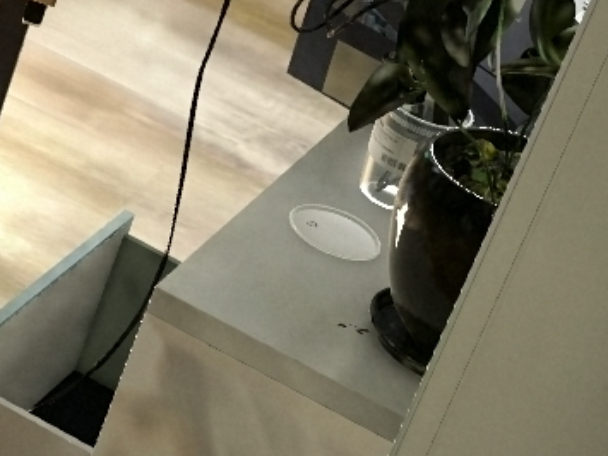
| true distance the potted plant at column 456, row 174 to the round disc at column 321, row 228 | 0.9 feet |
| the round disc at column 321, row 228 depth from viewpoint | 10.0 feet |
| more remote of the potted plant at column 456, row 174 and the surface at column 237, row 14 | the surface at column 237, row 14 |
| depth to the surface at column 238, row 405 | 9.2 feet |
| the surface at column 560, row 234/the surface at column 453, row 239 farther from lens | the surface at column 453, row 239 |
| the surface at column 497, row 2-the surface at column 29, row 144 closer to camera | the surface at column 497, row 2 |
